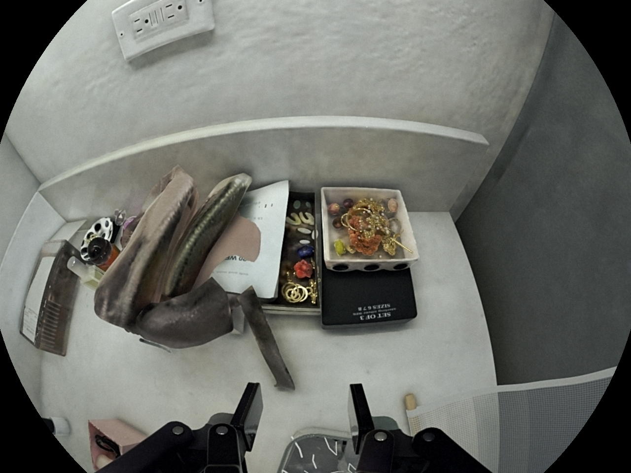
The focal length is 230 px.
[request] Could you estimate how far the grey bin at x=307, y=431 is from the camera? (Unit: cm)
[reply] Looks like 16.8 cm.
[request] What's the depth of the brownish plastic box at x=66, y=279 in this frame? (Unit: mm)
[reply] It's about 225 mm away.
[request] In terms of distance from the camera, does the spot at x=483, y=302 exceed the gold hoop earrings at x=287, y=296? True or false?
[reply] True
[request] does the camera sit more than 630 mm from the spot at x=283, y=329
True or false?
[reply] False
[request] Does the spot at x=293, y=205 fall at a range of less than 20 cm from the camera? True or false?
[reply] False
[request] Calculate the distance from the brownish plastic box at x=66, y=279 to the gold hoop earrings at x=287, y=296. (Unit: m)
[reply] The distance is about 0.422 m.
